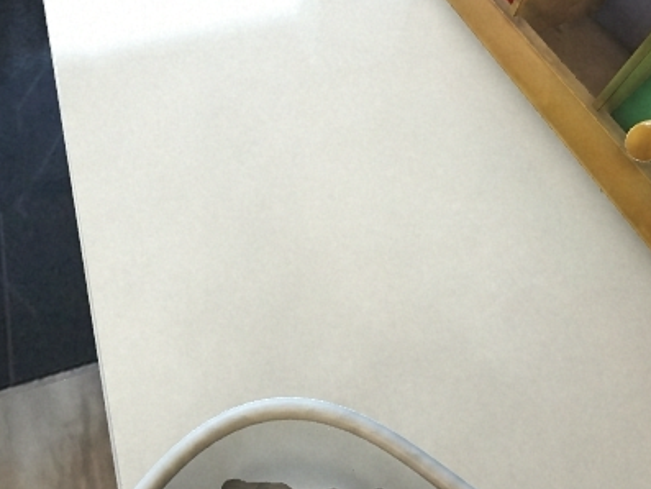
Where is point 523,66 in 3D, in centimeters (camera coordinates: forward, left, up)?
(25.7, -10.2, 9.0)

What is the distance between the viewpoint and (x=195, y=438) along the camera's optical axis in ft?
0.195

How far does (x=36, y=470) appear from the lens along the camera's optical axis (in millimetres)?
856

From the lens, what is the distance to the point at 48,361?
971 millimetres

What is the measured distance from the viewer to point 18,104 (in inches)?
52.78

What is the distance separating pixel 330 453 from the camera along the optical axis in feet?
0.263

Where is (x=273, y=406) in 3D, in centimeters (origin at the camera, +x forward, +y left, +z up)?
(6.3, 0.8, -2.5)

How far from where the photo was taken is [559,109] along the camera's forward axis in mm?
244

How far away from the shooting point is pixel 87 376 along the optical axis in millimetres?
964

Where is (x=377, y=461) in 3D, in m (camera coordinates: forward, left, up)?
(0.070, -0.008, -0.037)

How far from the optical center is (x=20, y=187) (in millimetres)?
1197

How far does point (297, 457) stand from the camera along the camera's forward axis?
8.9 centimetres
